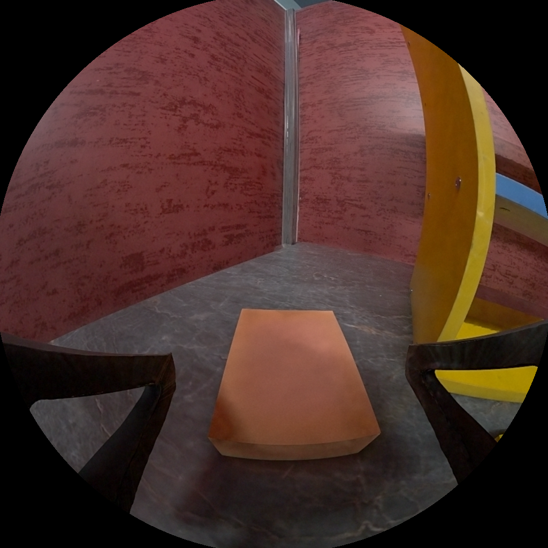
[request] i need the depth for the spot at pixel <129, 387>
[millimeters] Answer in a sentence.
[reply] The z-distance from the camera to the spot at pixel <129, 387> is 35 mm.
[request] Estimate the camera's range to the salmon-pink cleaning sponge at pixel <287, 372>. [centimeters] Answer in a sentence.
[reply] The range from the camera to the salmon-pink cleaning sponge at pixel <287, 372> is 8.9 cm.
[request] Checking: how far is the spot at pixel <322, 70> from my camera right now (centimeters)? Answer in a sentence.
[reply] The estimated depth of the spot at pixel <322, 70> from the camera is 31.6 cm.
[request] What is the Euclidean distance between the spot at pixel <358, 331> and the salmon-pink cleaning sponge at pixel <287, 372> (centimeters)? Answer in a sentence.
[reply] The Euclidean distance from the spot at pixel <358, 331> to the salmon-pink cleaning sponge at pixel <287, 372> measures 10.4 cm.
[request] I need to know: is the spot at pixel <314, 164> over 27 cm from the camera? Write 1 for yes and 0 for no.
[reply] 1
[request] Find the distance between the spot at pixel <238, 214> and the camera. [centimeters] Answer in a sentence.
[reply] From the viewpoint of this photo, the spot at pixel <238, 214> is 39.3 cm away.
